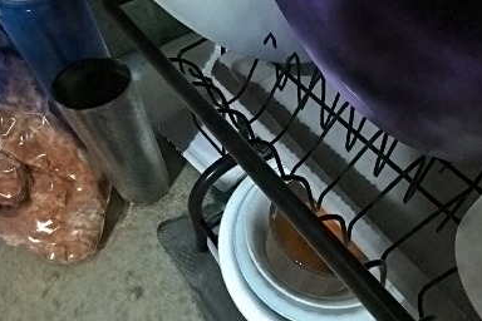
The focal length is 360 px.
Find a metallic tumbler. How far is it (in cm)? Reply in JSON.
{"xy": [108, 92], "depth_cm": 41.8}
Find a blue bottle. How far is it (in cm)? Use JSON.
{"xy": [39, 34], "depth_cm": 34.5}
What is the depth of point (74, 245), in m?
0.439
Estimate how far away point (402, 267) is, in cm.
15.8
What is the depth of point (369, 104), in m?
0.130
